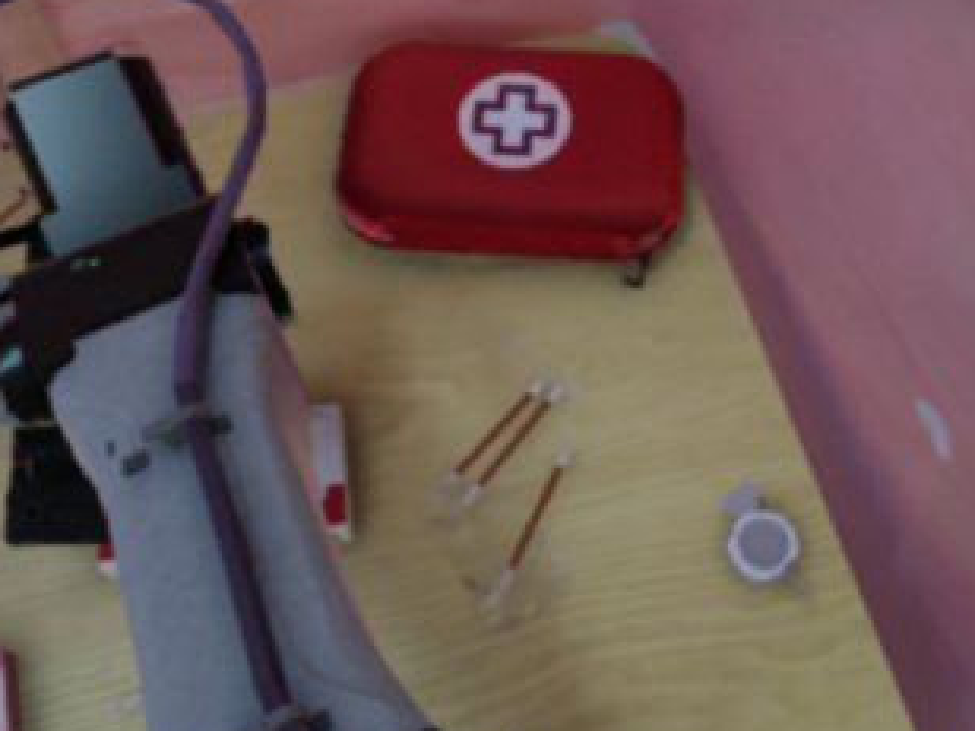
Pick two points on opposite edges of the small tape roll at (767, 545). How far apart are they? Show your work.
Real size: about 5.4 cm
Edge pixels: (744, 477), (770, 581)
Size in pixels = sqrt((770 - 744)^2 + (581 - 477)^2) = 107 px
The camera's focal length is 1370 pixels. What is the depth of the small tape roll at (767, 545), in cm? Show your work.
Depth = focal length * real size / size in pixels = 1370 * 5.4 / 107 = 69.1 cm
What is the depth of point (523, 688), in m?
0.689
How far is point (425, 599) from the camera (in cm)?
71.0
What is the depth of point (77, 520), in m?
0.555
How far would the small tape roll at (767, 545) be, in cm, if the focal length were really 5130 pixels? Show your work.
Depth = focal length * real size / size in pixels = 5130 * 5.4 / 107 = 258.9 cm
